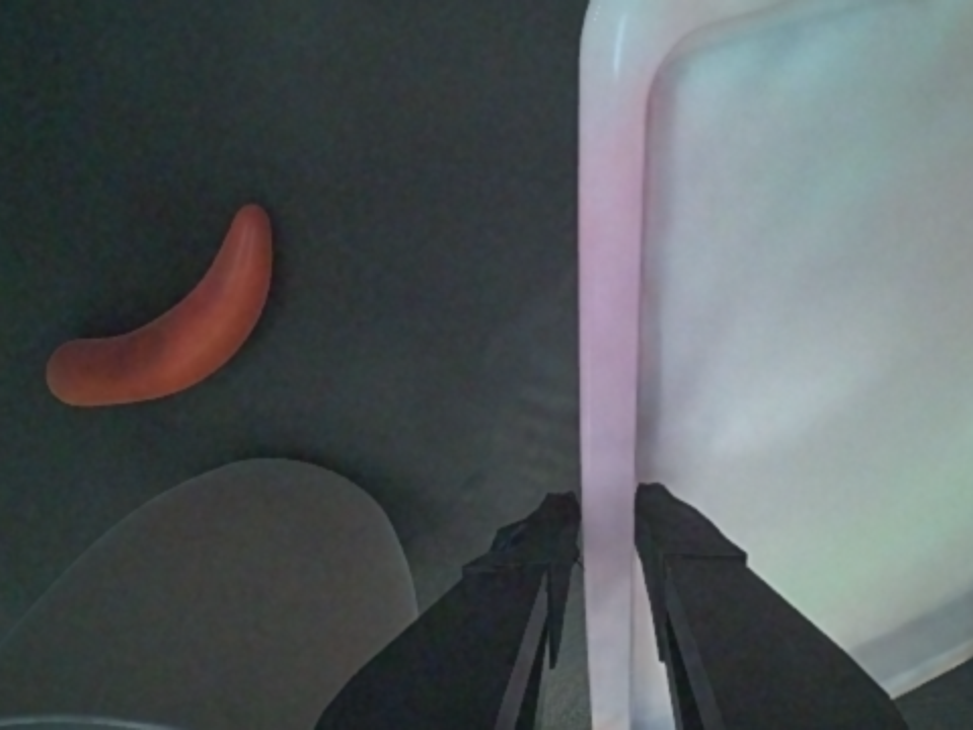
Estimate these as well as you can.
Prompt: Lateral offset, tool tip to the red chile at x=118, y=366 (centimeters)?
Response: 14.4 centimeters to the left.

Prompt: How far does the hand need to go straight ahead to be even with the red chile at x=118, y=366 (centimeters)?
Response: 7.7 centimeters.

